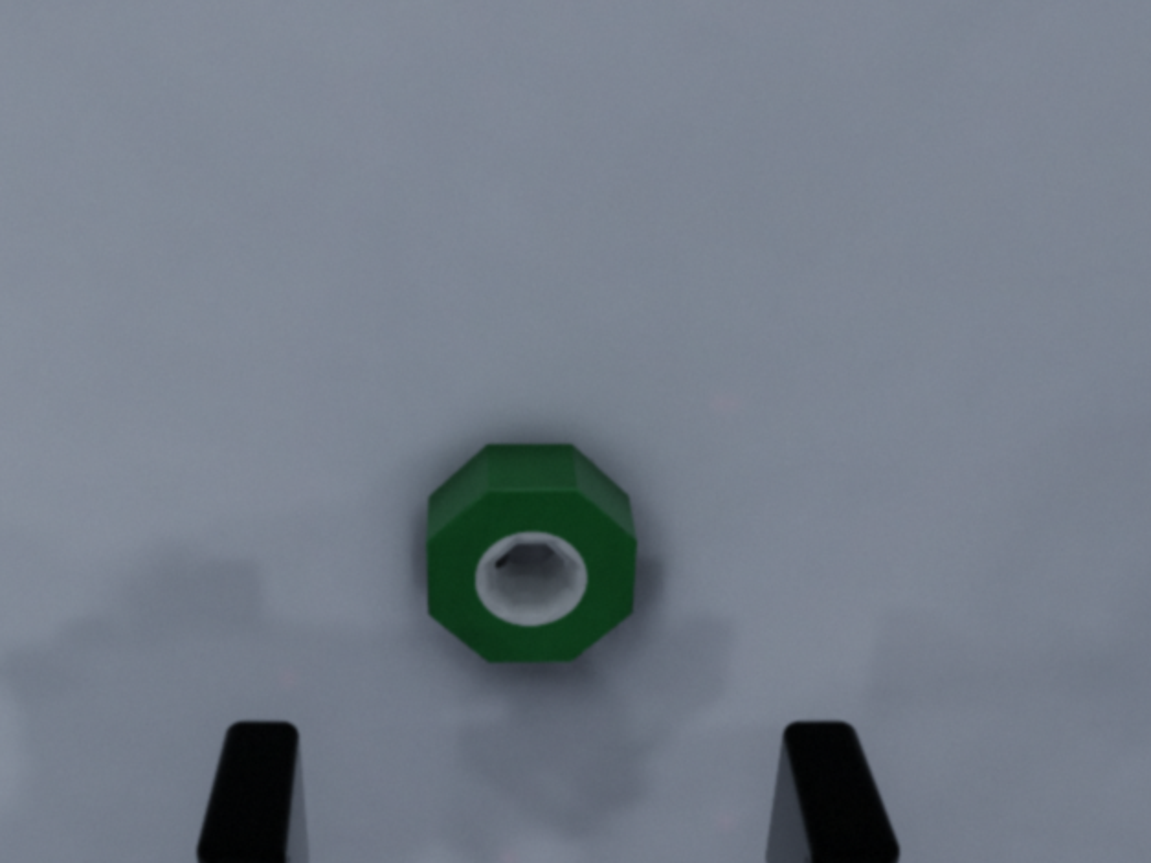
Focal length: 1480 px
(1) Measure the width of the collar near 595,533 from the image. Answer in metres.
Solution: roughly 0.026 meters
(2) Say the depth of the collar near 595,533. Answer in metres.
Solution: roughly 0.182 meters
